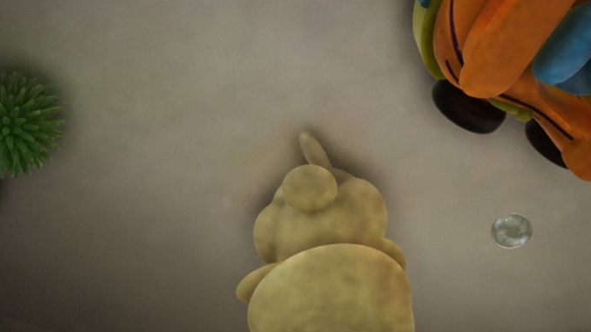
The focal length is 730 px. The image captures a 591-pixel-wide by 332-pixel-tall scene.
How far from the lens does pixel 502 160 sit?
312 millimetres

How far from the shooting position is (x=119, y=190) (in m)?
0.317

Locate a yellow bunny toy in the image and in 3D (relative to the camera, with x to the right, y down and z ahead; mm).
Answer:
(315,299), at (7, 44, 243)

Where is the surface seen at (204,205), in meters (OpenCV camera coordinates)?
(-0.040, 0.017, 0.322)

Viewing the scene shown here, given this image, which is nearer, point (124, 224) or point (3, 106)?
point (3, 106)

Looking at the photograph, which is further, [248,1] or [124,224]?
[124,224]

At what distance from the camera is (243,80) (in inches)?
11.34

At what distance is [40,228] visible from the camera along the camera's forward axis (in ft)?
1.076

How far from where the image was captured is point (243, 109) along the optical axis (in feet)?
0.969

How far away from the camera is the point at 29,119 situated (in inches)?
10.44

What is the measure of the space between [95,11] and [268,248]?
11.3cm

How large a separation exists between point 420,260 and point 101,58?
16.9 cm

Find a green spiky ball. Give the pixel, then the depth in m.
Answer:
(21, 108), 0.265 m

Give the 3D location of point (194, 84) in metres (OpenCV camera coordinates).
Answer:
(-0.039, -0.032, 0.289)

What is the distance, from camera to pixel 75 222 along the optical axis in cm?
32.7

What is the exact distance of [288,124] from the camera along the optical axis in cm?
30.0

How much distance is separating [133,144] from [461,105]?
13.3cm

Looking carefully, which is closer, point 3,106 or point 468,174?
point 3,106

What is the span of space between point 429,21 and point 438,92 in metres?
0.035
